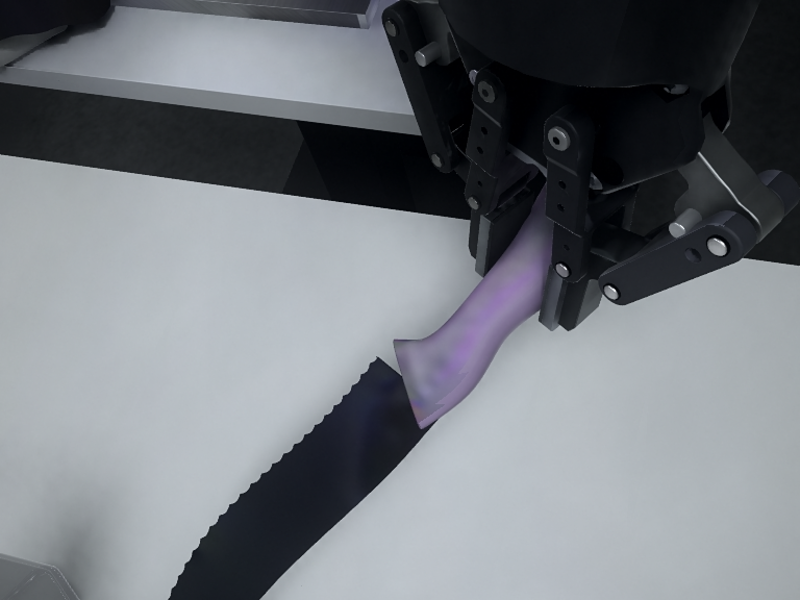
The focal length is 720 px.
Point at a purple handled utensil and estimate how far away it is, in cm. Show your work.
Location: (293, 492)
Endpoints: (352, 386), (413, 446)
Span in the image = √((413 − 352)² + (446 − 386)²) = 86 px
Actual span ≈ 3.5 cm
Depth = focal length × actual span ÷ span in the image = 720 × 3.5 ÷ 86 = 29.3 cm
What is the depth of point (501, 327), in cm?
26.7
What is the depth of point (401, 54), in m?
0.233
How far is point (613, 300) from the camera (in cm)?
22.3
